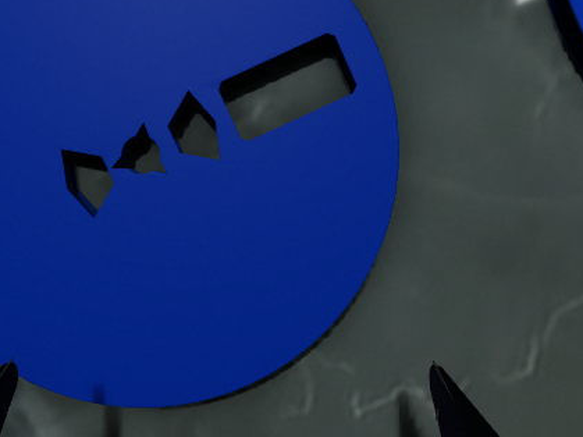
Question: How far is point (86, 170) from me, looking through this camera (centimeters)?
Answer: About 19.3 cm.

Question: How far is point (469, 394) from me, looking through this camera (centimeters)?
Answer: About 21.1 cm.

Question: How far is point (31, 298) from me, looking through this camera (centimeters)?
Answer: About 18.3 cm.

